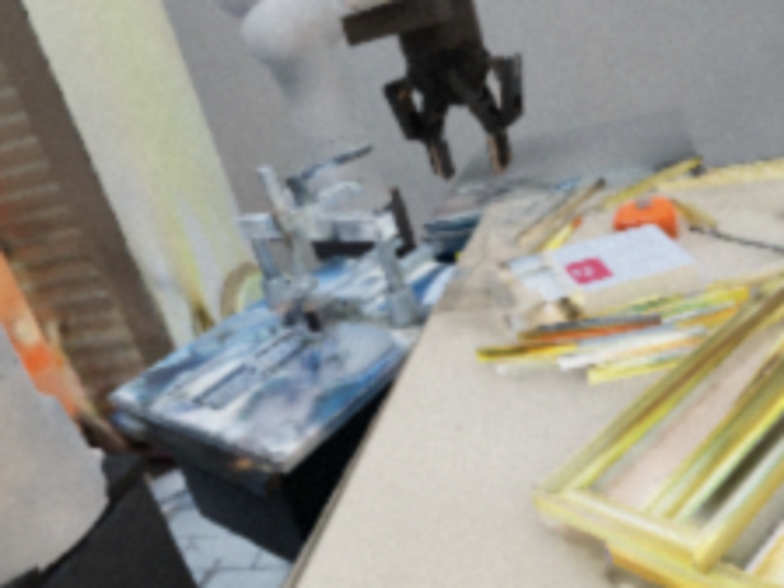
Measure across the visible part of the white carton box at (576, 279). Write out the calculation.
True span ≈ 19.5 cm
Opposite edges: (493, 298), (689, 254)
Span in pixels = sqrt((689 - 493)^2 + (298 - 254)^2) = 201 px
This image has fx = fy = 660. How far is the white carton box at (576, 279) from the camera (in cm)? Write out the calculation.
Depth = focal length * true span / span in pixels = 660 * 19.5 / 201 = 64.0 cm
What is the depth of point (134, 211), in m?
2.17
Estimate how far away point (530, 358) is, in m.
0.58
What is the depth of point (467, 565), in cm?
40.2
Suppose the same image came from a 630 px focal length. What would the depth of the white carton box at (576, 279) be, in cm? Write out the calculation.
Depth = focal length * true span / span in pixels = 630 * 19.5 / 201 = 61.1 cm
